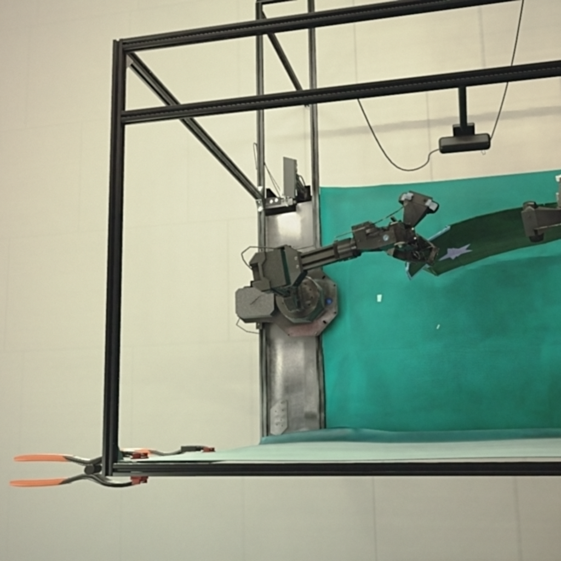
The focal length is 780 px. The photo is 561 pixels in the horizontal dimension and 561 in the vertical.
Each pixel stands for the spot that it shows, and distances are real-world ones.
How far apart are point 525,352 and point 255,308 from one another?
0.754 m

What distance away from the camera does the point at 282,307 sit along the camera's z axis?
218.5cm

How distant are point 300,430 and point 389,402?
266mm

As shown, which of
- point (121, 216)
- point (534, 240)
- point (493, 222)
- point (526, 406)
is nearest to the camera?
point (121, 216)

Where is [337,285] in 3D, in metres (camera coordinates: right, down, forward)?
(0.163, 0.013, 2.240)

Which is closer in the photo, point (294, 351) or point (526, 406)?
point (526, 406)

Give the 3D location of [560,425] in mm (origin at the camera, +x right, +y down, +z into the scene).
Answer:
(742, 384, 2067)

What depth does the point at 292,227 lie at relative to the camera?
7.698 feet

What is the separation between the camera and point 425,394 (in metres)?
2.165

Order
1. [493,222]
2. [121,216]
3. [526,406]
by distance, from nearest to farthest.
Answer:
[121,216] → [493,222] → [526,406]

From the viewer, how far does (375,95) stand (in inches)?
50.72

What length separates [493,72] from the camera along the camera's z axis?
1.239 metres

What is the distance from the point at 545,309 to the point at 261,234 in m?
0.840

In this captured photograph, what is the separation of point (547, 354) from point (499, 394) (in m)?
0.169

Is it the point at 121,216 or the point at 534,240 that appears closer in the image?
the point at 121,216

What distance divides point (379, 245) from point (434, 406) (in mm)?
649

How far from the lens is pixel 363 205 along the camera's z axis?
90.73 inches

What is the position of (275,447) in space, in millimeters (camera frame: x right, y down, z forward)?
(-11, 411, 1925)

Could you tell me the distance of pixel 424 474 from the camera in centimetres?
115.0

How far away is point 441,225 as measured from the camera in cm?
223.9

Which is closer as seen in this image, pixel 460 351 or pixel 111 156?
pixel 111 156

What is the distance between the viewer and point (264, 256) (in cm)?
183.7

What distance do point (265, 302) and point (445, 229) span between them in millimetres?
576
